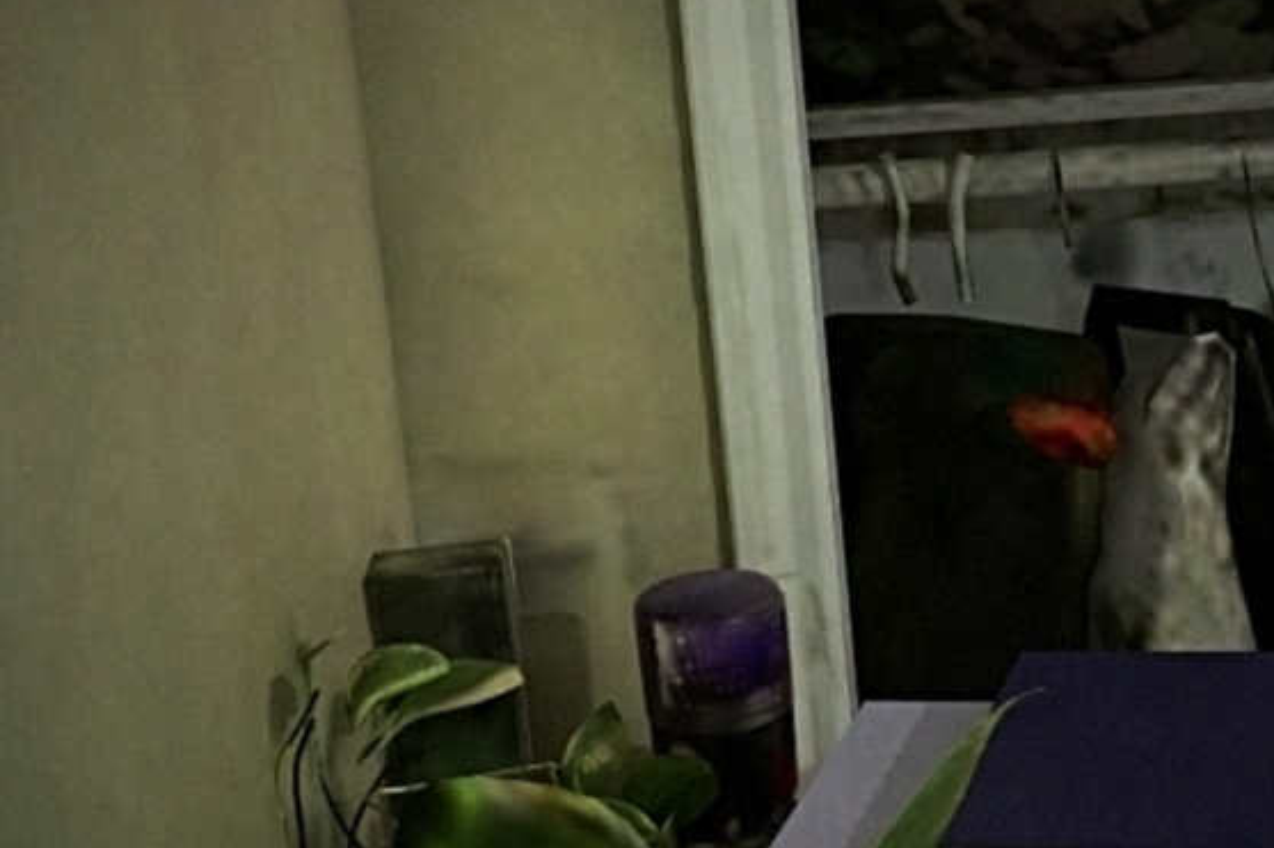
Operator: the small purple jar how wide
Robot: approx. 8.3 cm
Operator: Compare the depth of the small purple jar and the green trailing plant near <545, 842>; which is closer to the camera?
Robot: the green trailing plant
